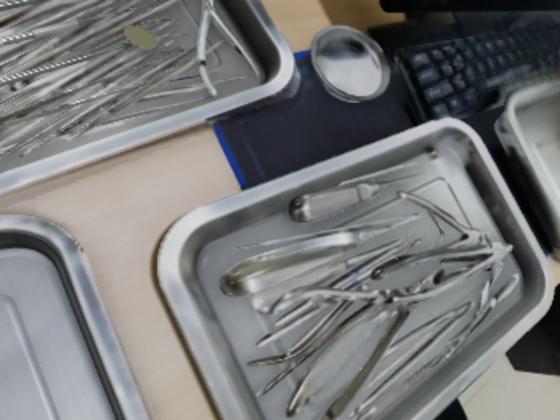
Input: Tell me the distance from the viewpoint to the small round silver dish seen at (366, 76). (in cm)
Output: 37.8
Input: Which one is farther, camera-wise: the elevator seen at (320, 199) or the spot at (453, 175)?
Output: spot at (453, 175)
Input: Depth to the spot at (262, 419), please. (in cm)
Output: 28.3
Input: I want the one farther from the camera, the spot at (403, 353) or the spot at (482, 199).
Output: spot at (482, 199)
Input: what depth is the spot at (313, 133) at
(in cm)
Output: 35.0
